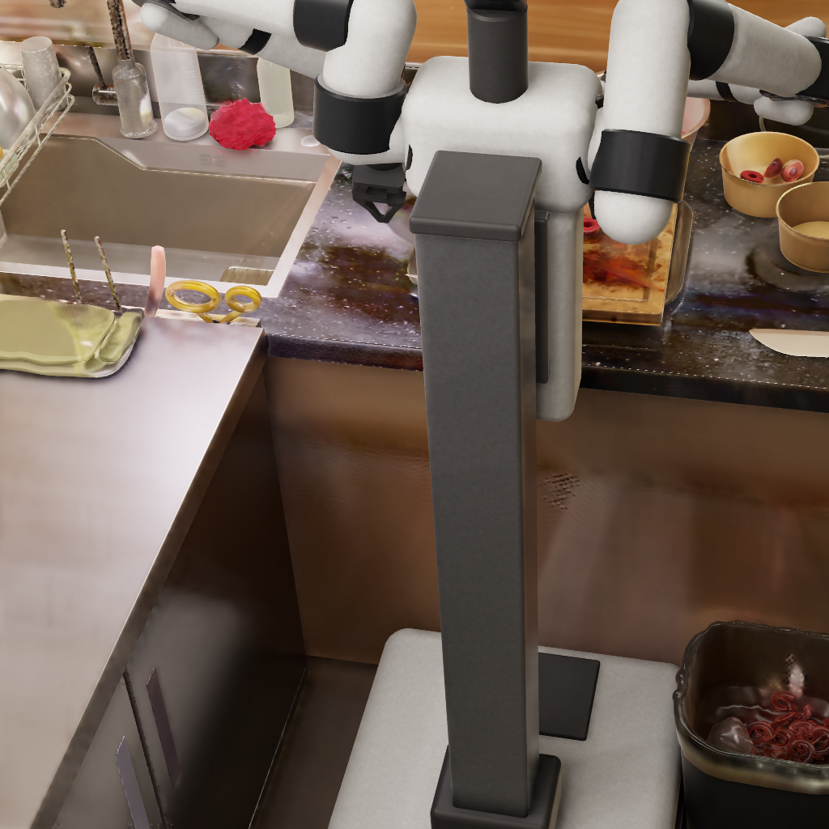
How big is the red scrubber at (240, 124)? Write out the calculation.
True size ≈ 10.2 cm
Edge pixels: (209, 132), (273, 117)
Size in the image = sqrt((273 - 209)^2 + (132 - 117)^2) = 66 px
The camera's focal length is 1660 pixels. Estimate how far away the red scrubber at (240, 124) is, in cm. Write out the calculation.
Distance from the camera = focal length * true size / size in the image = 1660 * 10.2 / 66 = 256.5 cm
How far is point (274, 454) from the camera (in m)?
2.342
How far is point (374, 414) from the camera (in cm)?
233.3
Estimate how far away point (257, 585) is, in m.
2.331
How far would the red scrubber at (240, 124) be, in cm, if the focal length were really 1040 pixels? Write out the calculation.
Distance from the camera = focal length * true size / size in the image = 1040 * 10.2 / 66 = 160.7 cm
